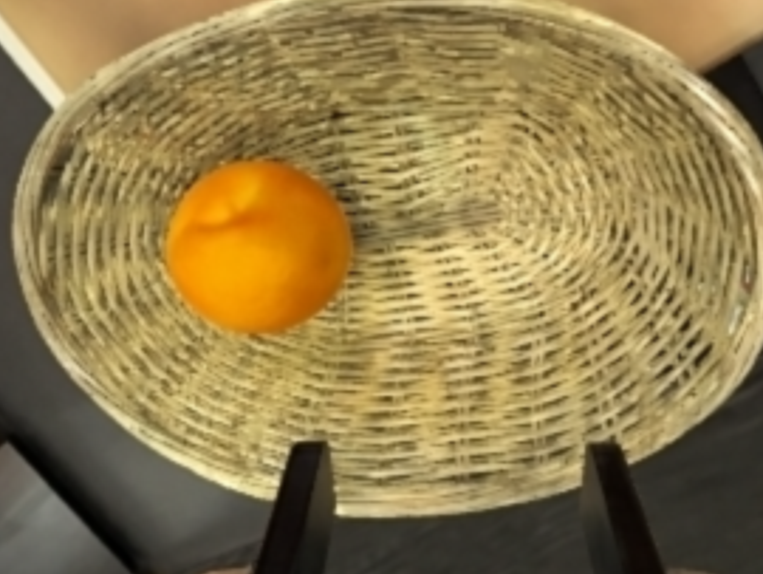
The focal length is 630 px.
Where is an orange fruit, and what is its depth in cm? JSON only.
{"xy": [219, 253], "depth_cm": 18.2}
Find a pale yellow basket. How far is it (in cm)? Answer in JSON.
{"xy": [558, 63], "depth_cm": 16.0}
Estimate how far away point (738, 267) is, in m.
0.164
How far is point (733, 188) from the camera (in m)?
0.156
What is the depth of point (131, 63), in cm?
16.6
